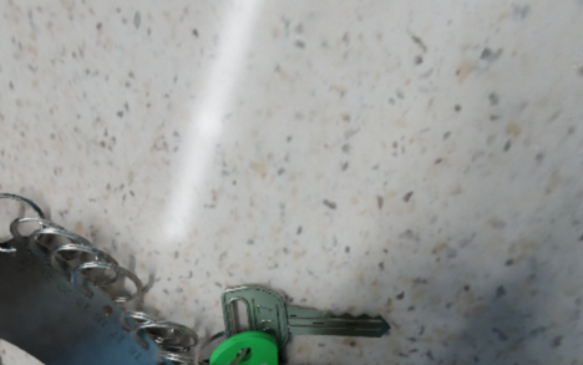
**How far away from the viewer does the metal plate at [34, 315] sit (mm)? Use a full sentence.**
As far as I can tell, the metal plate at [34, 315] is 95 mm from the camera.

**How far away from the viewer does the spot at [238, 188] sit (mm)? Use a full sentence.**
As far as I can tell, the spot at [238, 188] is 81 mm from the camera.

**How far away from the viewer does the spot at [349, 102] sit (mm)? Use a full sentence.**
As far as I can tell, the spot at [349, 102] is 72 mm from the camera.

